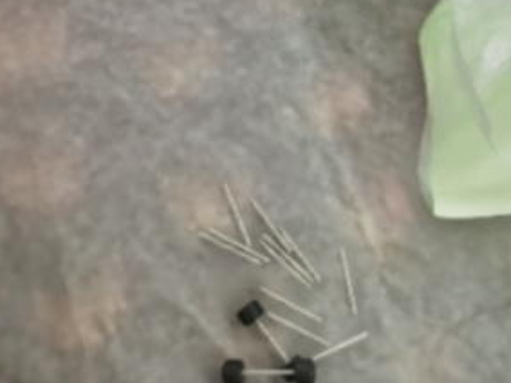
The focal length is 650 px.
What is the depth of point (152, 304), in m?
0.223
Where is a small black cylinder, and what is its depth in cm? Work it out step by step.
Pixel: (304, 373)
Edges: (222, 372), (315, 372)
Size in pixels = 315 - 222 = 93 px
True size ≈ 3.0 cm
Depth = focal length × true size / size in pixels = 650 × 3.0 / 93 = 21.0 cm
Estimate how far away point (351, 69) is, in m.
0.261
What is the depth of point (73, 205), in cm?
22.8
